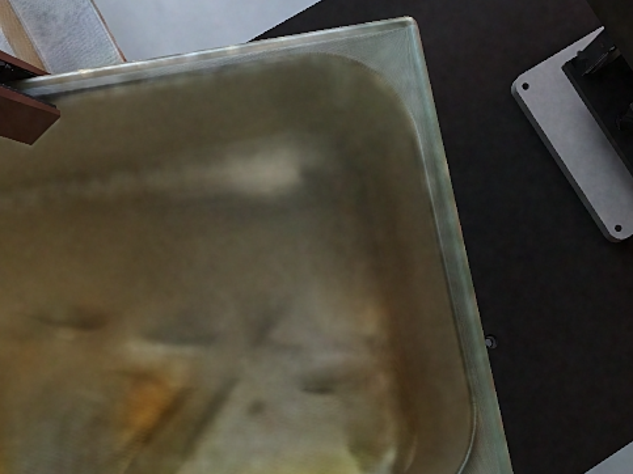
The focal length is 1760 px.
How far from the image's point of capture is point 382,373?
3.405 feet

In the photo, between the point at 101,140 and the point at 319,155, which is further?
the point at 319,155

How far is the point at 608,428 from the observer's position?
1.51 metres

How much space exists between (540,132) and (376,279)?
544 millimetres

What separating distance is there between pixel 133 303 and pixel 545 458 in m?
0.57

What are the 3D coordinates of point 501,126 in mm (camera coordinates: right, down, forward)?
(163, -97, 1551)

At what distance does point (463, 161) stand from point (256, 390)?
0.56 metres

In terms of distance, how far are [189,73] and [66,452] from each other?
0.807ft

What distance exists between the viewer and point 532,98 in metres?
1.54

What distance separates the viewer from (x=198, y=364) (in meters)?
1.03

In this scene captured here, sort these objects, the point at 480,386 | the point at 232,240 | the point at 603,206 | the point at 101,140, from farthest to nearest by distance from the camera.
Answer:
the point at 603,206 → the point at 232,240 → the point at 101,140 → the point at 480,386

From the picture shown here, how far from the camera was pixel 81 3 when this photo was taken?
1067 millimetres

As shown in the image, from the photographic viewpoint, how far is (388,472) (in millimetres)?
1026

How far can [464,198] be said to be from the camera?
1532 mm

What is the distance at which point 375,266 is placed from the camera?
1.04 metres

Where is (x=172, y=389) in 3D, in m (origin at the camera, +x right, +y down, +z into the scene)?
(-0.084, 0.089, 1.027)

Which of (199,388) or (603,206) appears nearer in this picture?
(199,388)

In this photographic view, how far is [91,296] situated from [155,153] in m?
0.09

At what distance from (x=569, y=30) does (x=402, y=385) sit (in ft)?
2.10

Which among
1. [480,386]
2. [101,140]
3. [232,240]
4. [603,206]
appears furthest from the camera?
[603,206]

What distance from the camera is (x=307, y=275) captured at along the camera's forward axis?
1.05 m

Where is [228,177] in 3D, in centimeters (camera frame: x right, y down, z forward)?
(-5.2, -3.6, 105.2)
